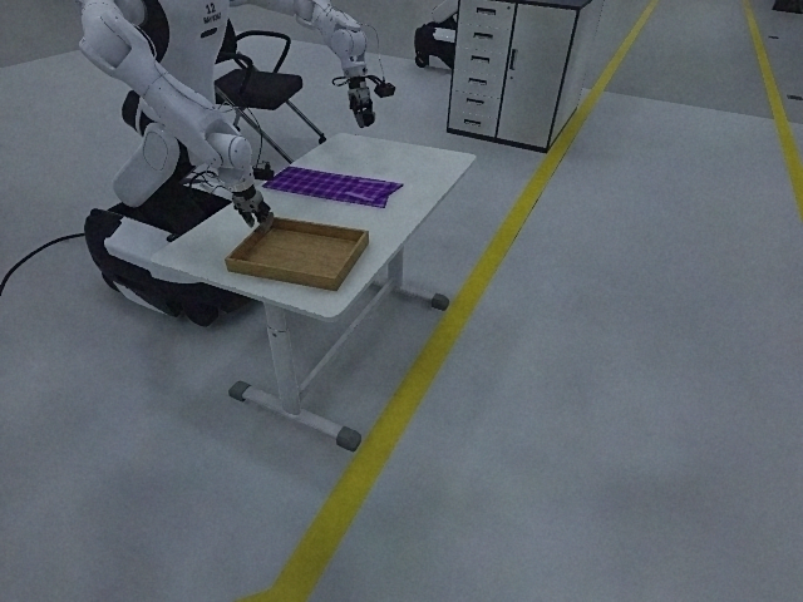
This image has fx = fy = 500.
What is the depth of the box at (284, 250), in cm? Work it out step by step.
Actual size ≈ 31.5 cm
Opposite edges: (239, 244), (356, 261)
Apparent size = √((356 - 239)² + (261 - 244)²) = 118 px
Distance = focal length · actual size / apparent size = 500 · 31.5 / 118 = 133.5 cm
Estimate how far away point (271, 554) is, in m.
1.350
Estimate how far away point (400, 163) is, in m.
1.775
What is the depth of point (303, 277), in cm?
121.3
